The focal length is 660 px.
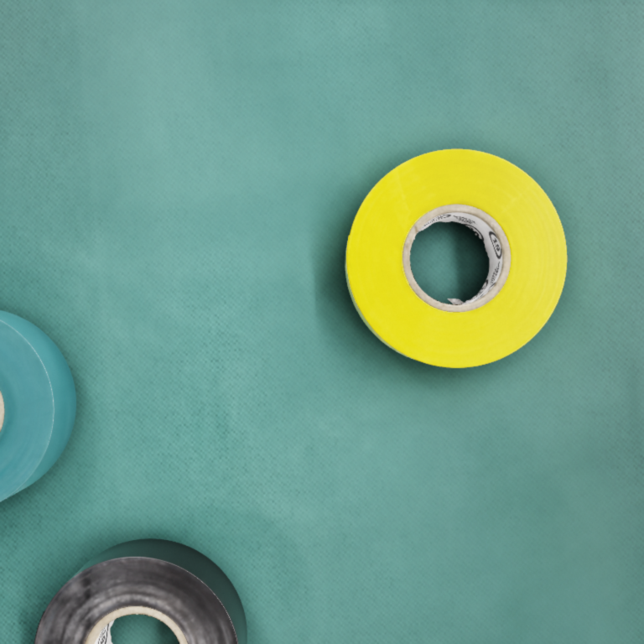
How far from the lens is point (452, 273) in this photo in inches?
9.68

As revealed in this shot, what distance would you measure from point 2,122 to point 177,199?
0.233 feet

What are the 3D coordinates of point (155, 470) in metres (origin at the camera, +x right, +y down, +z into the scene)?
(-0.062, 0.055, 0.246)

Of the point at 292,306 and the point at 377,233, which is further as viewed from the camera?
the point at 292,306

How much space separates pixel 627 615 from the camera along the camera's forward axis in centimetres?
24.5

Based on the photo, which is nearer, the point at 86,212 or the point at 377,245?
the point at 377,245

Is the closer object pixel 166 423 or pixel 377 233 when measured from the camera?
pixel 377 233

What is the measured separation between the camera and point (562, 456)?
245 millimetres

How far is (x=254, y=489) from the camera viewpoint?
246 millimetres

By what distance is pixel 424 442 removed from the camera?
0.806 feet

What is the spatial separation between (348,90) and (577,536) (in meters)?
0.185

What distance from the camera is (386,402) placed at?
9.68 inches

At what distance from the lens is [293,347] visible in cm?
24.6

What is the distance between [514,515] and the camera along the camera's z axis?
0.245 metres

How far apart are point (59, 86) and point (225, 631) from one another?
0.204m

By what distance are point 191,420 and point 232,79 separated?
0.128 meters

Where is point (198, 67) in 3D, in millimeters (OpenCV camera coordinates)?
(-46, -95, 247)
